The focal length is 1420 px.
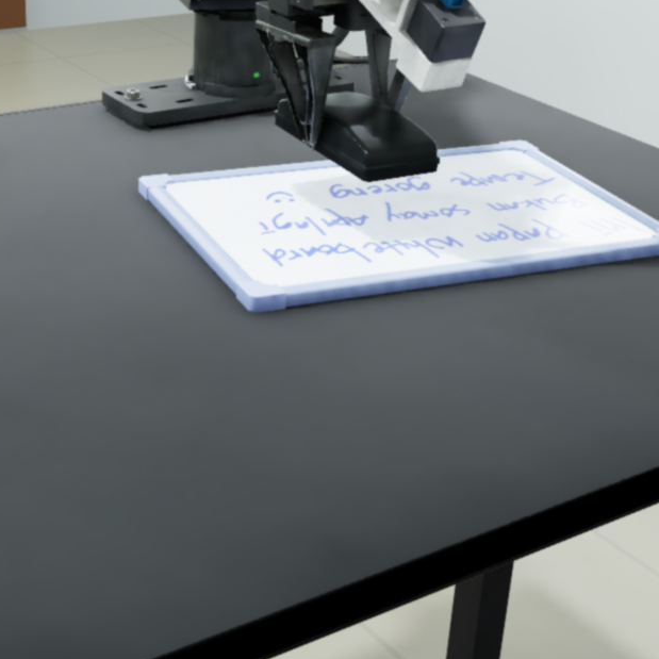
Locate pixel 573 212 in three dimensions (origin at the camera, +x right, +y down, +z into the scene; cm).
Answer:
(15.9, -7.6, 93.2)

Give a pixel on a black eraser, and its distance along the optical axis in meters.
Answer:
[384, 148], 0.845 meters

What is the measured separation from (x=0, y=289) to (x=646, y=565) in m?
1.301

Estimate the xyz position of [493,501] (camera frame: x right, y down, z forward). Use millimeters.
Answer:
(72, 75, 623)

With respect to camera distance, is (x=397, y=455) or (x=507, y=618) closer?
(x=397, y=455)

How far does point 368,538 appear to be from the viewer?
0.592 m

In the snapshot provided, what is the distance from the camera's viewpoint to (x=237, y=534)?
23.15 inches

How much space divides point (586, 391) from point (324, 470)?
6.31 inches

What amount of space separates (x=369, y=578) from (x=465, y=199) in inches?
16.71

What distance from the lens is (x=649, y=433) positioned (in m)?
0.687

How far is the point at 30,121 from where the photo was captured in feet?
3.464

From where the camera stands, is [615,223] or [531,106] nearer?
[615,223]

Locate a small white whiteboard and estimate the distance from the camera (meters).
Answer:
(313, 237), 0.865 meters

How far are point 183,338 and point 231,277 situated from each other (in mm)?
66

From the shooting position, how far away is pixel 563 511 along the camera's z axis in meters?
0.625

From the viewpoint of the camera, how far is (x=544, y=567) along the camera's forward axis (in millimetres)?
1873

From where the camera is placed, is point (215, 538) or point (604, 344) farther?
point (604, 344)

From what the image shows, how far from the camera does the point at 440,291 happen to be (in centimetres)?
82.4

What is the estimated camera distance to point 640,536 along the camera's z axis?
1956 mm
